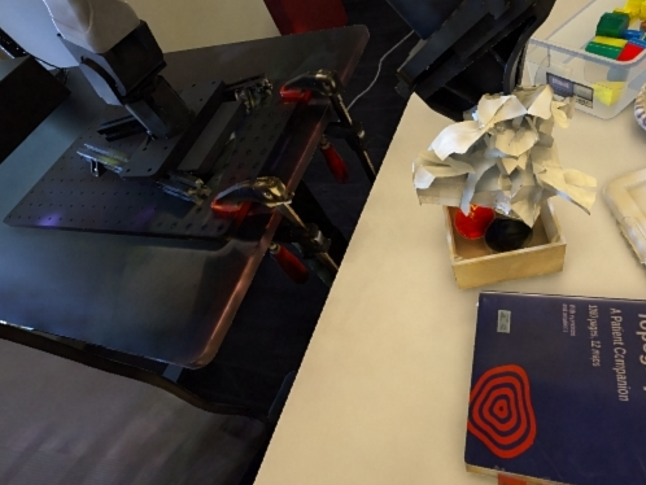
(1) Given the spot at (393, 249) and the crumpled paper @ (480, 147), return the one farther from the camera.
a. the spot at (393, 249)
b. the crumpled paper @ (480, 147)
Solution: a.
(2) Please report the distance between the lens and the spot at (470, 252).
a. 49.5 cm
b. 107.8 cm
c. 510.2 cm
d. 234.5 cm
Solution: a.
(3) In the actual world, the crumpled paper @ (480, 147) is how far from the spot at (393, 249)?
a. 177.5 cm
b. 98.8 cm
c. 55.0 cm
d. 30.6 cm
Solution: d.
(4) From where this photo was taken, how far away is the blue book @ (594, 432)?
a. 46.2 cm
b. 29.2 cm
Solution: b.
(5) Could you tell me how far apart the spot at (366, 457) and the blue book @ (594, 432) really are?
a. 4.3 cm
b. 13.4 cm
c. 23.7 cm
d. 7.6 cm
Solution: c.
